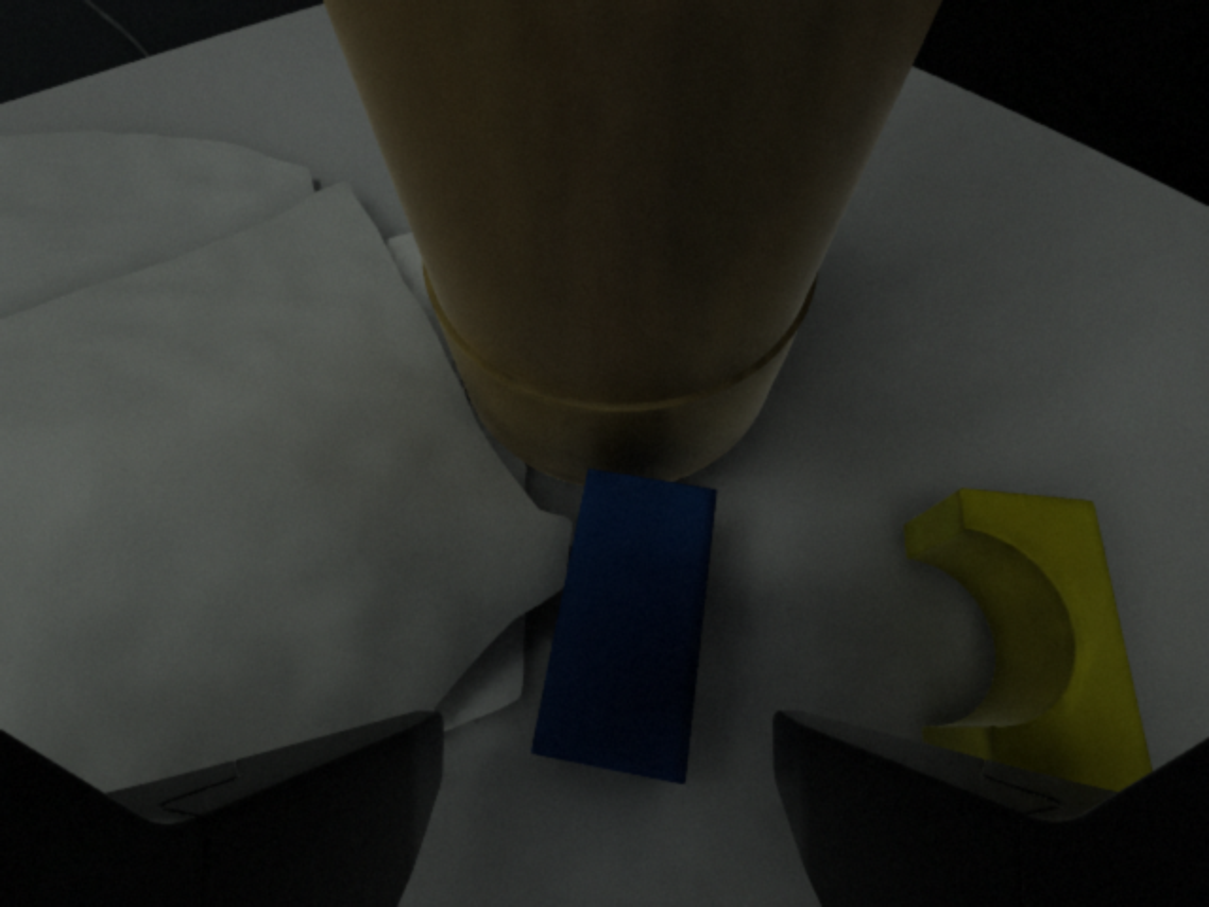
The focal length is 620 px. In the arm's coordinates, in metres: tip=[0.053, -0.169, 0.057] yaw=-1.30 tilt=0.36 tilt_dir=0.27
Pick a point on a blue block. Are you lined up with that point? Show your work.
Blue block: pixel (626, 677)
Where the gripper would land: (607, 747)
Offset right in the image ≈ 0.003 m
Offset up in the image ≈ 0.013 m
Image right, in the arm's axes = (cos(yaw), sin(yaw)) = (cos(-1.30), sin(-1.30)) = (0.267, -0.964)
Image up, in the arm's axes = (-sin(yaw), cos(yaw)) = (0.964, 0.267)
Move = offset right * image right + offset up * image up = 0.003 * (0.267, -0.964) + 0.013 * (0.964, 0.267) = (0.013, 0.001) m
Target = tip + move = (0.053, -0.169) + (0.013, 0.001) = (0.066, -0.168) m
Distance to move = sqrt(0.013^2 + 0.001^2) = 0.013 m
Lined up (within 0.02 m)? 0.013 < 0.02, so yes
